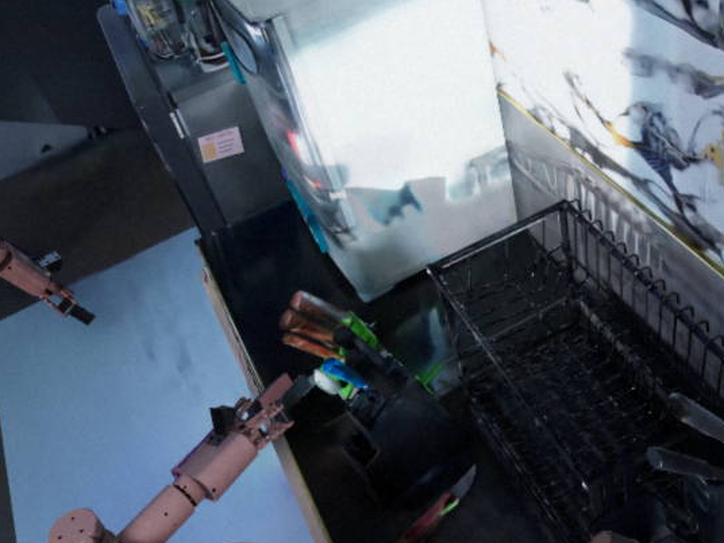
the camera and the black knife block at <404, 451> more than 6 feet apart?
no
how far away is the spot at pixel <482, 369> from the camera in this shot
4.3 feet
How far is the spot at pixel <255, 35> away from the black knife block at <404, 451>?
2.0 feet
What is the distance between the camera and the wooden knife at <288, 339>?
3.8 feet
